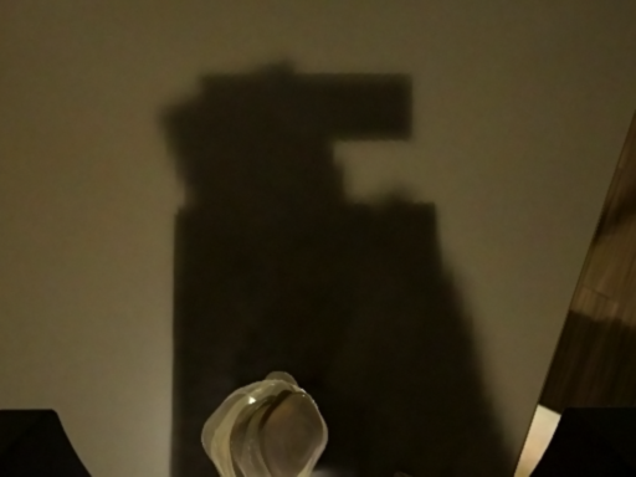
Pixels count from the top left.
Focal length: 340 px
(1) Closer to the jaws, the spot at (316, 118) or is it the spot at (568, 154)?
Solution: The spot at (316, 118).
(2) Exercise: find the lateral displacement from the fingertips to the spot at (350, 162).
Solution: Right by 17 millimetres.
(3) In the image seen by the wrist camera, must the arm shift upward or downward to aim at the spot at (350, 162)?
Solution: Up.
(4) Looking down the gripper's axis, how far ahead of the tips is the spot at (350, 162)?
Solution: 60 millimetres.
